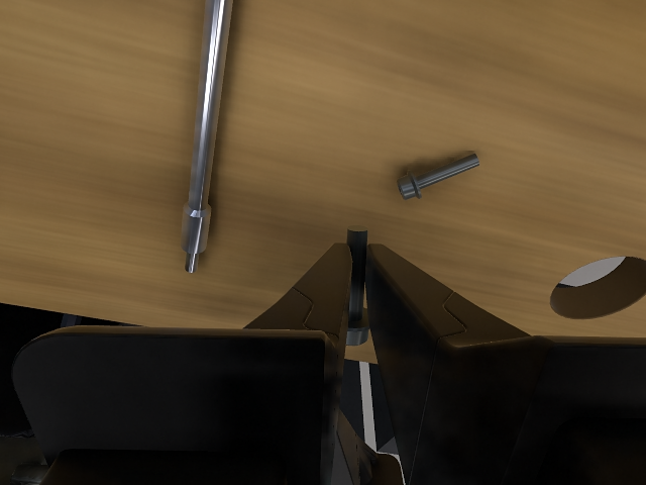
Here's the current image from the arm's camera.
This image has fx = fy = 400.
Quick check: fingertips to the silver socket extension bar at column 220, row 30, along the approach axis, how far?
(A) 6 cm
(B) 4 cm
B
How should the TCP move vertically in its camera image, up or down, to point straight at the silver socket extension bar at column 220, row 30?
(A) down
(B) up
B
how much do we shift the wrist sideways to center the fingers on the silver socket extension bar at column 220, row 30
(A) right 4 cm
(B) left 4 cm
B
